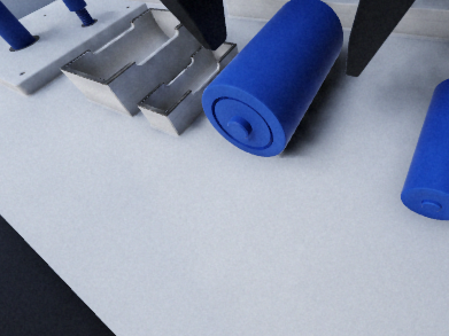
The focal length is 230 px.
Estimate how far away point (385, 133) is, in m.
0.087
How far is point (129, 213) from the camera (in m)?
0.083
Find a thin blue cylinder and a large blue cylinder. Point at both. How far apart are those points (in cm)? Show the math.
Thin blue cylinder: at (444, 158), depth: about 6.2 cm
Large blue cylinder: at (254, 103), depth: about 6.5 cm
Difference in the image plane: about 5.3 cm
Depth difference = 6.5 - 6.2 = 0.3 cm
Total distance = sqrt(difference in the image plane^2 + depth difference^2) = sqrt(5.3^2 + 0.3^2) = 5.3 cm
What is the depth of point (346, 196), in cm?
7.5
